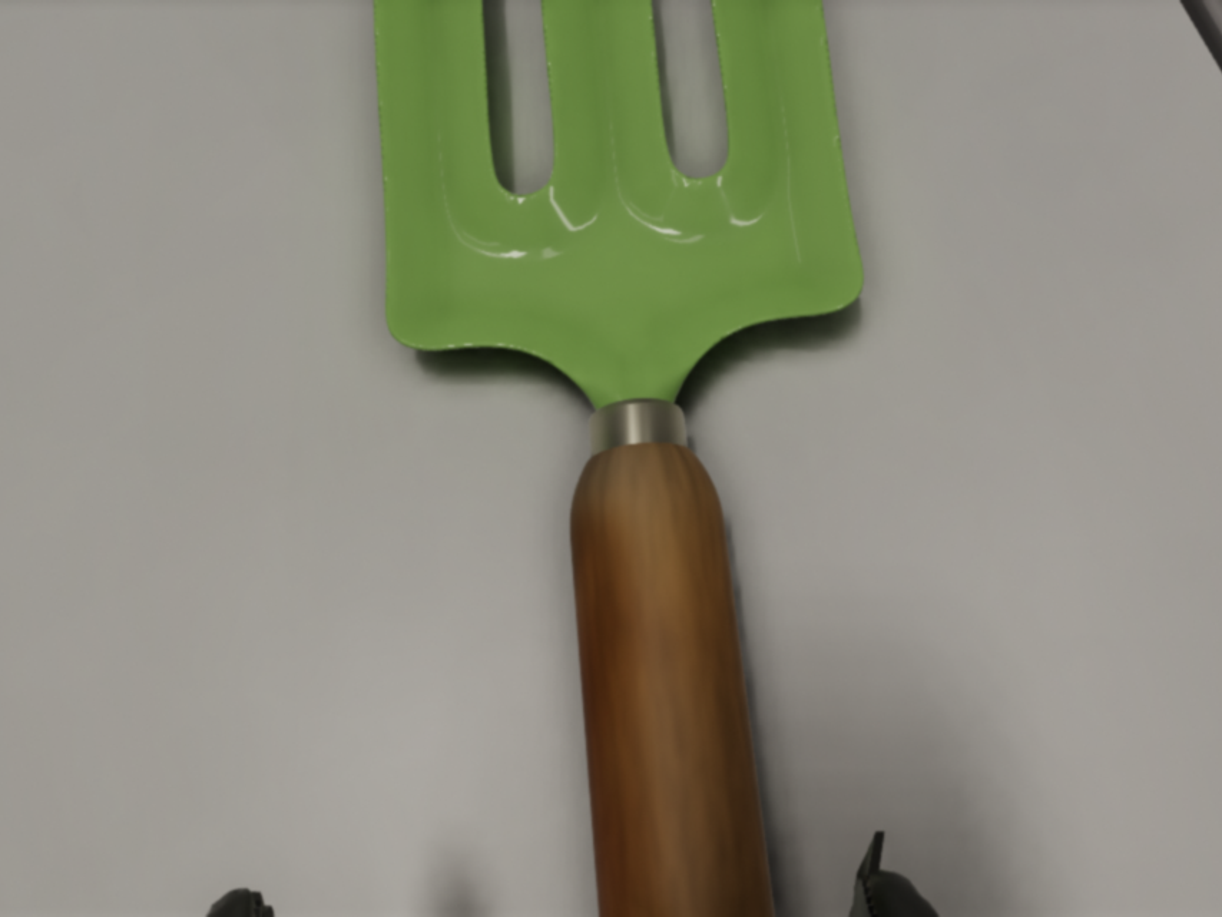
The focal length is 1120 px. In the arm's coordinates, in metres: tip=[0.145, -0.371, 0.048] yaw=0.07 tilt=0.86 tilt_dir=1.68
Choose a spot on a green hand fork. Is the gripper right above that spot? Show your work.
Green hand fork: pixel (572, 278)
Going straight down, the gripper lands at: (590, 892)
Offset right in the picture ≈ -0.003 m
Offset up in the picture ≈ 0.088 m
Picture right, in the arm's axes = (cos(yaw), sin(yaw)) = (cos(0.07), sin(0.07)) = (0.998, 0.070)
Picture up, in the arm's axes = (-sin(yaw), cos(yaw)) = (-0.070, 0.998)
Move = offset right × picture right + offset up × picture up = -0.003 × (0.998, 0.070) + 0.088 × (-0.070, 0.998) = (-0.009, 0.088) m
Goal = tip + move = (0.145, -0.371) + (-0.009, 0.088) = (0.136, -0.283) m
Distance to move = √((-0.009)² + 0.088²) = 0.088 m
Lined up (within 0.02 m)? 0.088 ≥ 0.02, so no
